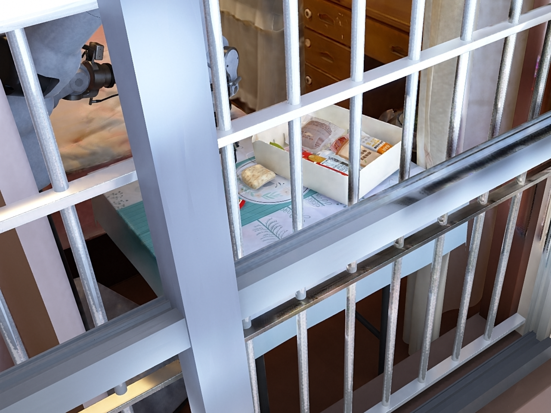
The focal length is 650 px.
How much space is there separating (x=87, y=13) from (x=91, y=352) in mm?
518

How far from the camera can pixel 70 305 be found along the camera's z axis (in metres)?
1.009

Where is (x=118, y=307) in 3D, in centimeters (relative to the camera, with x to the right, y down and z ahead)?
(-44.8, 28.8, 184.3)

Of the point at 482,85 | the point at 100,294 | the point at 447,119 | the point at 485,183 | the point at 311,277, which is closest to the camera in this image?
the point at 311,277

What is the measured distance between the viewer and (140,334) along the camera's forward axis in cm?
84.1

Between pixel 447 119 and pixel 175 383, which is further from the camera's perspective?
pixel 175 383

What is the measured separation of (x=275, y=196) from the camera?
152.5 centimetres

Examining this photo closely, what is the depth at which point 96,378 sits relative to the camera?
0.822 meters

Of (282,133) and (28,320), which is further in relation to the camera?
(282,133)

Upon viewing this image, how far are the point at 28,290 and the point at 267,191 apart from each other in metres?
0.620

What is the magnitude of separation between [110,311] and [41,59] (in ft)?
3.136

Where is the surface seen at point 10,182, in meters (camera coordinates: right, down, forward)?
(-0.349, -0.032, 0.853)

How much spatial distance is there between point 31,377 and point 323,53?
6.759 feet

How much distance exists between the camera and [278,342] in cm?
132.5

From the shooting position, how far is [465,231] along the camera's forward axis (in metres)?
1.533

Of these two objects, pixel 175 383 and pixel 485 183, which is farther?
pixel 175 383

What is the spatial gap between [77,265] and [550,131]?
0.858 meters

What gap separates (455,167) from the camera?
44.57 inches

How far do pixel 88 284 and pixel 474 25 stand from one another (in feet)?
2.916

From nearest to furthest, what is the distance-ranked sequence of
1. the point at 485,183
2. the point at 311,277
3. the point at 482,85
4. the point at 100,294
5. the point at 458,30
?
the point at 311,277
the point at 485,183
the point at 458,30
the point at 482,85
the point at 100,294

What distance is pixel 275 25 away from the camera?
8.707 ft

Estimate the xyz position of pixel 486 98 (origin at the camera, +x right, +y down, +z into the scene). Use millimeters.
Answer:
(532, -273, 1628)

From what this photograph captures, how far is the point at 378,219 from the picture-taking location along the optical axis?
1005 mm
